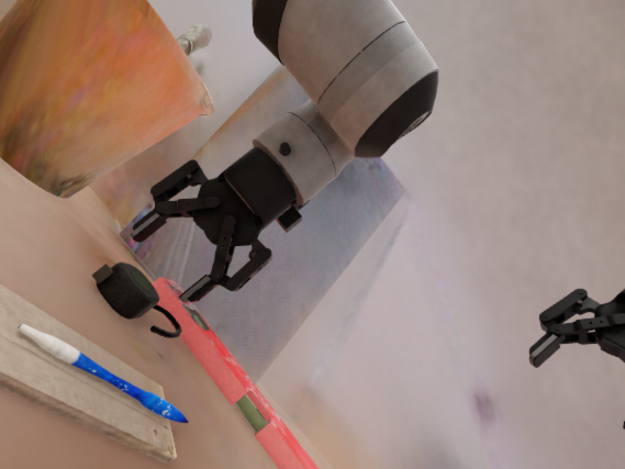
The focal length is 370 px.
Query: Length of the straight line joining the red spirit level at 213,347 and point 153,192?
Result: 0.210 meters.
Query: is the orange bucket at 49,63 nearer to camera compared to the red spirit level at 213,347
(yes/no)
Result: Yes.
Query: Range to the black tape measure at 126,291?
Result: 0.347 meters.
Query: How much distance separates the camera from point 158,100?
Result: 0.420 meters.
